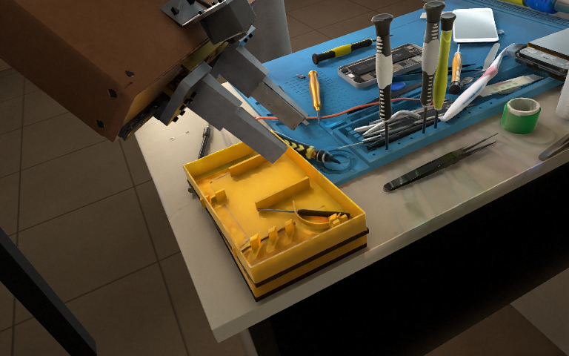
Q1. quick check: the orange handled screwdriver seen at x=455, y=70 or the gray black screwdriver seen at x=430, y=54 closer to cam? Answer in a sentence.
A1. Of the orange handled screwdriver seen at x=455, y=70 and the gray black screwdriver seen at x=430, y=54, the camera is closer to the gray black screwdriver.

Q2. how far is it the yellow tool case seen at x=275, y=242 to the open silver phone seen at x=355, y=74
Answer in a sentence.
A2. The direct distance between the yellow tool case seen at x=275, y=242 and the open silver phone seen at x=355, y=74 works out to 315 millimetres.

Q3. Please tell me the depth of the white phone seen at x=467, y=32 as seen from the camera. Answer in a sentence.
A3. Measured from the camera, the white phone seen at x=467, y=32 is 602 millimetres away.

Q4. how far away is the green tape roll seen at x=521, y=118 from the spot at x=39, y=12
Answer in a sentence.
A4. Taking depth into account, the spot at x=39, y=12 and the green tape roll seen at x=521, y=118 are 410 millimetres apart.

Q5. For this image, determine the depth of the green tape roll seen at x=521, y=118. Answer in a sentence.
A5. From the viewpoint of this photo, the green tape roll seen at x=521, y=118 is 413 millimetres away.

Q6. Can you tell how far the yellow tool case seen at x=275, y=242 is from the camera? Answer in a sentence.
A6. The yellow tool case seen at x=275, y=242 lies at roughly 325 millimetres from the camera.

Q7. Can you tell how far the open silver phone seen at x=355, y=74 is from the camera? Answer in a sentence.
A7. The distance between the lens and the open silver phone seen at x=355, y=74 is 557 millimetres.

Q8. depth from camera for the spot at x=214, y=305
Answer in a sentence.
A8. Looking through the camera, the spot at x=214, y=305 is about 321 millimetres away.

